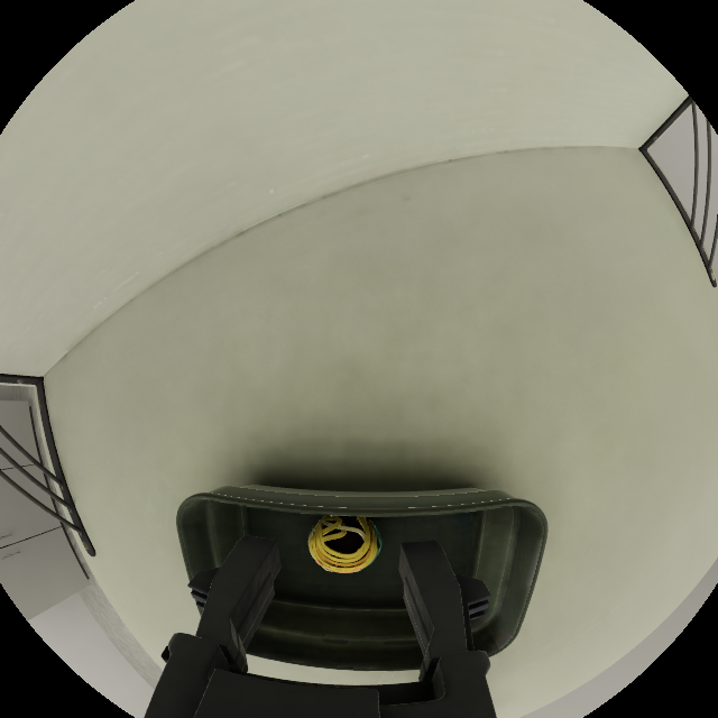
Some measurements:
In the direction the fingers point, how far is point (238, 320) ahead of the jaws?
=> around 6 cm
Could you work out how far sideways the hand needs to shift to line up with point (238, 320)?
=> left by 6 cm
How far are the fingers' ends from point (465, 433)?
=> around 9 cm
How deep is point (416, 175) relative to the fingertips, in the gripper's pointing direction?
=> around 7 cm
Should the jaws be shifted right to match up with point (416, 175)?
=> yes
